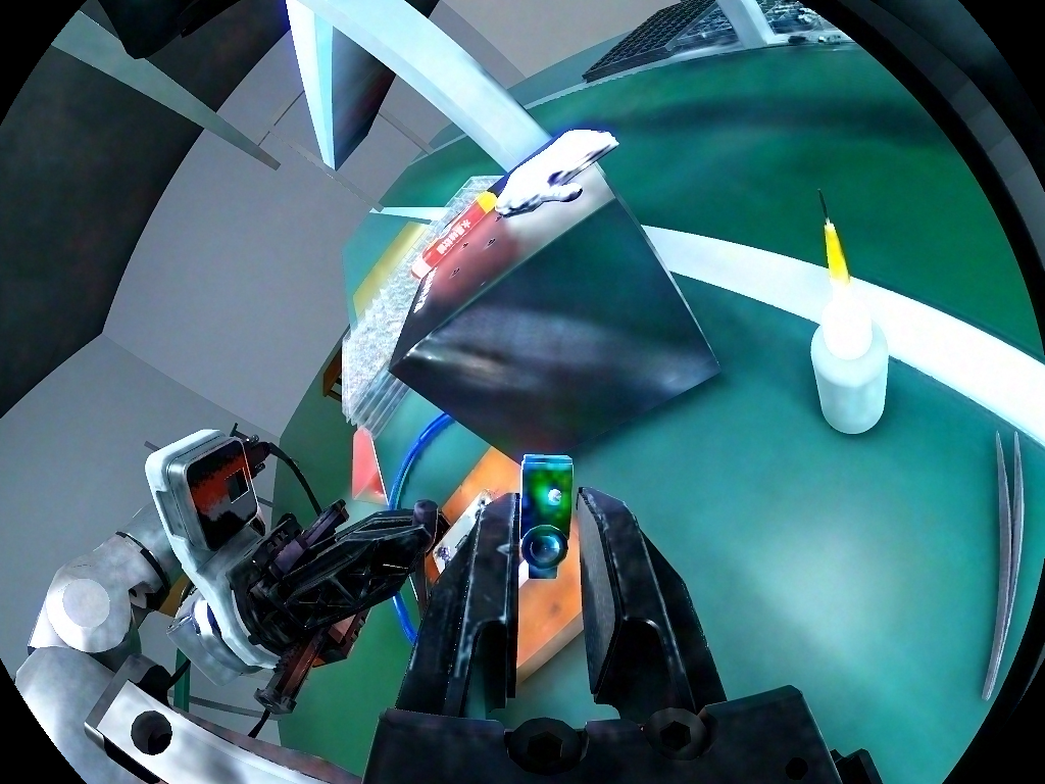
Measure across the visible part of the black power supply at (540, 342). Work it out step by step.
Actual span ≈ 15.6 cm
Opposite edges: (477, 222), (591, 438)
Apparent span = √((591 − 477)² + (438 − 222)²) = 244 px
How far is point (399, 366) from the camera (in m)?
0.204
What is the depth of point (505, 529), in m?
0.070
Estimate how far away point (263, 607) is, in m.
0.130
